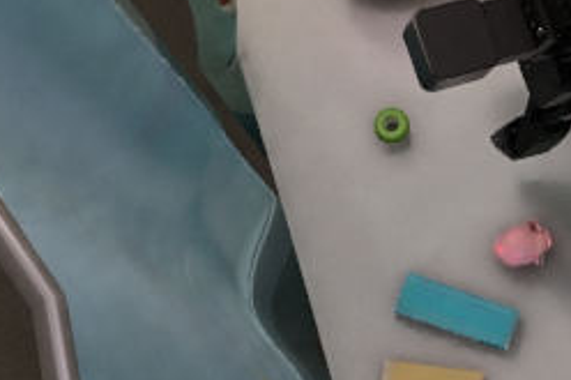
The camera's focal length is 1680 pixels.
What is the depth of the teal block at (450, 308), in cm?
128.8
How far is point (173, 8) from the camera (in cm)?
215.2
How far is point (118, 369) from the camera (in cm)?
62.3
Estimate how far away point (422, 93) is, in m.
1.34
